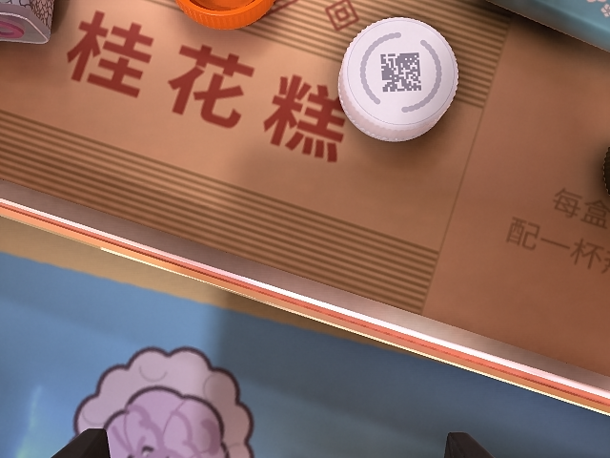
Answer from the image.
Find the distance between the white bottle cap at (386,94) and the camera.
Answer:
16.7 centimeters.
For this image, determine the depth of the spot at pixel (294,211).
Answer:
17.7 centimeters.
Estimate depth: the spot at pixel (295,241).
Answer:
17.6 centimeters.
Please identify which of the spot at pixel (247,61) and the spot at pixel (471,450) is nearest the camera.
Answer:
The spot at pixel (471,450).
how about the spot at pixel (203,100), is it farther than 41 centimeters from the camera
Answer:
No.
